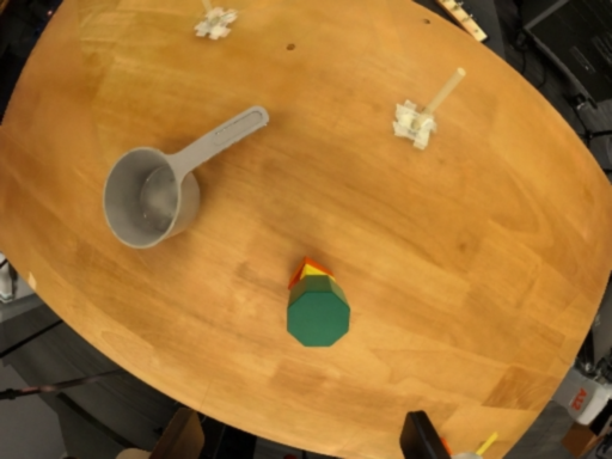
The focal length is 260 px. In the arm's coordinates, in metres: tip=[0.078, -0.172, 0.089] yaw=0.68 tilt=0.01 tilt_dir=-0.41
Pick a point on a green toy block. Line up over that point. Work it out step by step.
Green toy block: at (310, 301)
Where the gripper would land: (303, 297)
Gap right in the image ≈ 0.005 m
Gap up in the image ≈ 0.035 m
Image right, in the arm's axes = (cos(yaw), sin(yaw)) = (cos(0.68), sin(0.68)) = (0.778, 0.629)
Image up, in the arm's axes = (-sin(yaw), cos(yaw)) = (-0.629, 0.778)
Move = gap right × image right + gap up × image up = 0.005 × (0.778, 0.629) + 0.035 × (-0.629, 0.778) = (-0.018, 0.030) m
New position = tip + move = (0.078, -0.172) + (-0.018, 0.030) = (0.060, -0.142) m
Distance to move = √((-0.018)² + 0.030²) = 0.035 m
Already lined up (within 0.02 m)? 0.035 ≥ 0.02, so no
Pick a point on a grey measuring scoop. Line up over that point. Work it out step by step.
Grey measuring scoop: at (139, 188)
Where the gripper would land: (303, 297)
Gap right in the image ≈ -0.173 m
Gap up in the image ≈ 0.113 m
Image right, in the arm's axes = (cos(yaw), sin(yaw)) = (cos(0.68), sin(0.68)) = (0.778, 0.629)
Image up, in the arm's axes = (-sin(yaw), cos(yaw)) = (-0.629, 0.778)
Move = gap right × image right + gap up × image up = -0.173 × (0.778, 0.629) + 0.113 × (-0.629, 0.778) = (-0.206, -0.021) m
New position = tip + move = (0.078, -0.172) + (-0.206, -0.021) = (-0.128, -0.193) m
Distance to move = √((-0.206)² + (-0.021)²) = 0.207 m
Already lined up (within 0.02 m)? 0.207 ≥ 0.02, so no
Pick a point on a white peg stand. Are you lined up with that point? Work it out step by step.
White peg stand: at (416, 122)
Where the gripper would land: (303, 297)
Gap right in the image ≈ 0.111 m
Gap up in the image ≈ 0.175 m
Image right, in the arm's axes = (cos(yaw), sin(yaw)) = (cos(0.68), sin(0.68)) = (0.778, 0.629)
Image up, in the arm's axes = (-sin(yaw), cos(yaw)) = (-0.629, 0.778)
Move = gap right × image right + gap up × image up = 0.111 × (0.778, 0.629) + 0.175 × (-0.629, 0.778) = (-0.024, 0.206) m
New position = tip + move = (0.078, -0.172) + (-0.024, 0.206) = (0.054, 0.034) m
Distance to move = √((-0.024)² + 0.206²) = 0.207 m
Lined up (within 0.02 m)? 0.207 ≥ 0.02, so no
